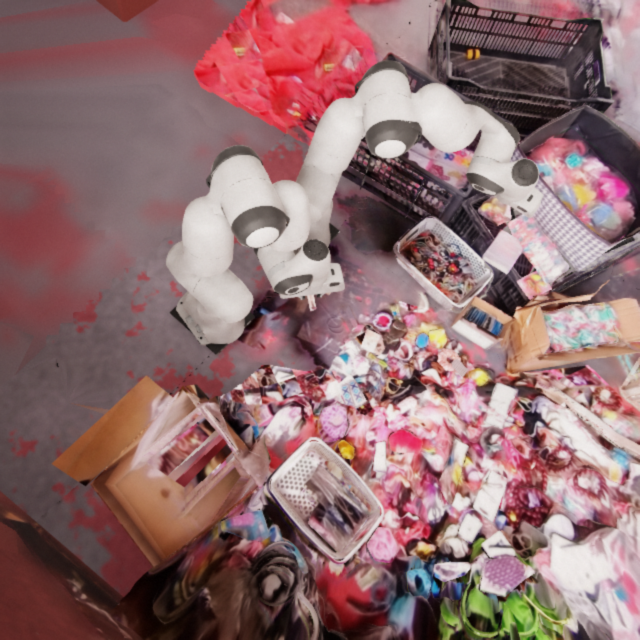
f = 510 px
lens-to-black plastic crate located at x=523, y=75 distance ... 7 ft
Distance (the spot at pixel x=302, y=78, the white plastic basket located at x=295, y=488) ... 5 ft
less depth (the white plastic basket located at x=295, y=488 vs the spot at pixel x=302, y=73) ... The white plastic basket located at x=295, y=488
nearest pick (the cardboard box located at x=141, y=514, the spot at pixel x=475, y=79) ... The cardboard box located at x=141, y=514
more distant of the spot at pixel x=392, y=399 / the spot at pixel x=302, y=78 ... The spot at pixel x=302, y=78
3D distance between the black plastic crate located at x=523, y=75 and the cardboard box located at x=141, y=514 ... 7 ft
